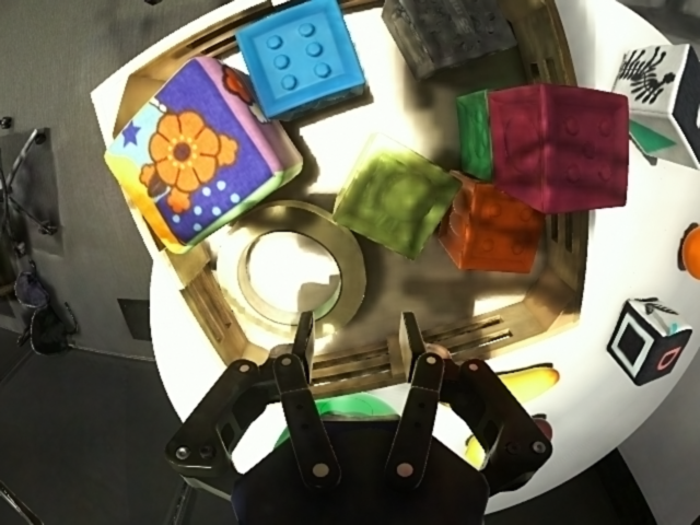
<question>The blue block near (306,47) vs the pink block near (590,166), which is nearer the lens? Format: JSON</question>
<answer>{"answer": "pink block"}</answer>
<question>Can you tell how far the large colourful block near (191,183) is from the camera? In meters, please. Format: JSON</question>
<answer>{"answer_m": 0.129}</answer>
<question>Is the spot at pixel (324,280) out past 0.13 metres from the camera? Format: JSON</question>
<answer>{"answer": true}</answer>
